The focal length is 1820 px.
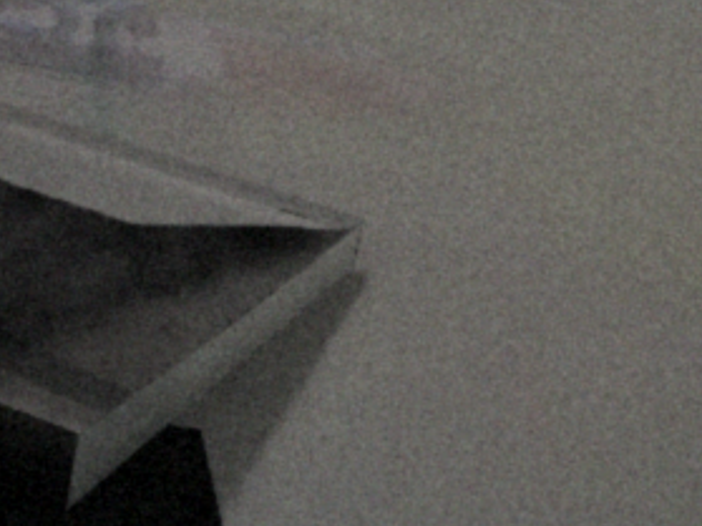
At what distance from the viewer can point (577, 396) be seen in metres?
0.402

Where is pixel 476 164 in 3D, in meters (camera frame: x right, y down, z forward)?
(0.037, -0.029, 0.548)

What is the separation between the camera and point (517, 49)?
27.51 inches

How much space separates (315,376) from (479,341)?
0.174ft

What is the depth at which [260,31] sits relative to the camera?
0.642m

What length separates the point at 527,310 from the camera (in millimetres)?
444

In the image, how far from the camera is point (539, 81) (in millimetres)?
659

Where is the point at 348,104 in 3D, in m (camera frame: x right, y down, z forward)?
(-0.001, -0.050, 0.579)

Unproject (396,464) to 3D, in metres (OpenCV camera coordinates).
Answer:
(0.009, 0.039, 0.352)

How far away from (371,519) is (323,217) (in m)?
0.118

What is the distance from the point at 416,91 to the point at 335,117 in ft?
0.182

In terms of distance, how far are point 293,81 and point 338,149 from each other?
0.065 m

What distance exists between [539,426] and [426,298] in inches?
2.50

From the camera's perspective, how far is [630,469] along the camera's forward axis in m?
0.374

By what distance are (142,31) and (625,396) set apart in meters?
0.262

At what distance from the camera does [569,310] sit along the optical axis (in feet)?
1.477

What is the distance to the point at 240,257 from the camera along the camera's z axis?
0.397 meters

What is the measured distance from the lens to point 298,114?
55.7 centimetres
